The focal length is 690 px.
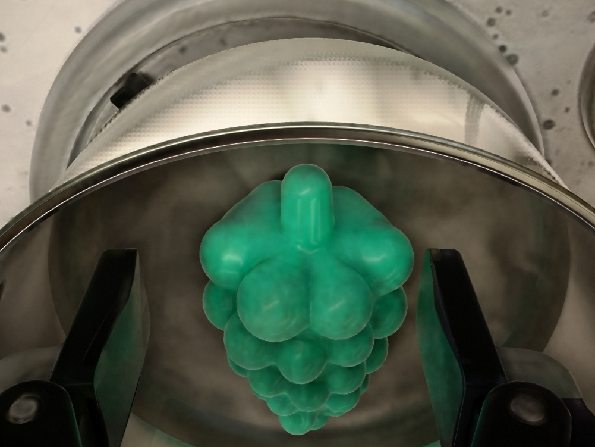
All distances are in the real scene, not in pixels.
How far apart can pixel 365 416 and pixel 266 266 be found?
85 mm

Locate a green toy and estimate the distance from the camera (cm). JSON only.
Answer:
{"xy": [320, 306], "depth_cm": 12.9}

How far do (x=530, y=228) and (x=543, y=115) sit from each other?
0.029 meters

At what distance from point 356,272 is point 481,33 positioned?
0.065 meters

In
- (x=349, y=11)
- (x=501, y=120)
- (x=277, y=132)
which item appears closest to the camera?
(x=277, y=132)

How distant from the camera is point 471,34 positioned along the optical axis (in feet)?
0.502

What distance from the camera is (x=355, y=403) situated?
160 mm

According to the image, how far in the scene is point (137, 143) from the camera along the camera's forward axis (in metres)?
0.101

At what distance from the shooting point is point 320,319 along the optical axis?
0.427 ft

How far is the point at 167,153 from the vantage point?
0.290ft

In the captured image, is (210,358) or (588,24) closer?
(588,24)

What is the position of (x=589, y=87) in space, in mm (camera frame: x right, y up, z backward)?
(69, 32, -163)

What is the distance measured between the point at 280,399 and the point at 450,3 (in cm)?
9.8

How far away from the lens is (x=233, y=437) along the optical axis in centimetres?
19.4

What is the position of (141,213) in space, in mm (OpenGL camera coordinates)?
(-37, 2, -165)

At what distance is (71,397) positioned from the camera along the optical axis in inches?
4.14

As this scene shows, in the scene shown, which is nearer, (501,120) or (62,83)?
(501,120)

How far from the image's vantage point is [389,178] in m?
0.159
